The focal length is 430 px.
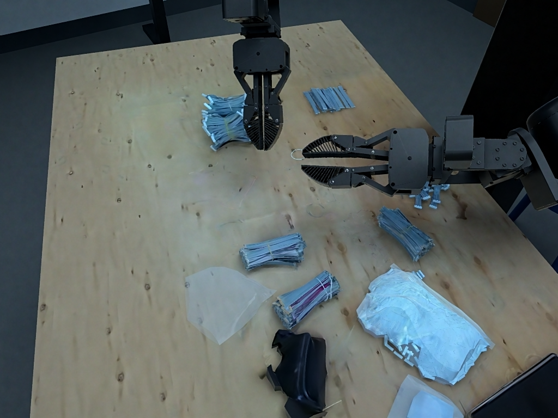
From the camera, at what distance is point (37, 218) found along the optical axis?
1.715m

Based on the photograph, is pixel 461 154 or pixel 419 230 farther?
pixel 419 230

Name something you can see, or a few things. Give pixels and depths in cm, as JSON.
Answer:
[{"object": "black plastic shell", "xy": [297, 383], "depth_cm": 56.2}, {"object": "translucent plastic sheet", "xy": [212, 297], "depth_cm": 64.2}]

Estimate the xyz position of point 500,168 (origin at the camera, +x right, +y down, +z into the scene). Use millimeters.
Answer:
(258, -47, 500)

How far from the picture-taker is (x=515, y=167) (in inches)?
19.52

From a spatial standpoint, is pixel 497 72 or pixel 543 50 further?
pixel 497 72

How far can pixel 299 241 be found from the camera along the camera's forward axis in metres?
0.681

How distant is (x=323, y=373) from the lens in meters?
0.581

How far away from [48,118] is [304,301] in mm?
2018

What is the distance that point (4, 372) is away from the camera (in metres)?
1.311

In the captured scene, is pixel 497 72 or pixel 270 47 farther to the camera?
pixel 497 72

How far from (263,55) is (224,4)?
0.114 meters

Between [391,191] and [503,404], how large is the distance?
0.305 meters

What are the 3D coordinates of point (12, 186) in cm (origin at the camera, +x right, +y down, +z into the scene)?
(-113.6, -9.4, 182.8)

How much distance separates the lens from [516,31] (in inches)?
30.35

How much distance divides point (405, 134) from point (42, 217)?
161.4 cm

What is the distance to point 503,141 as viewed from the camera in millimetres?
502

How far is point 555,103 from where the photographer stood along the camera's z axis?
0.509 metres
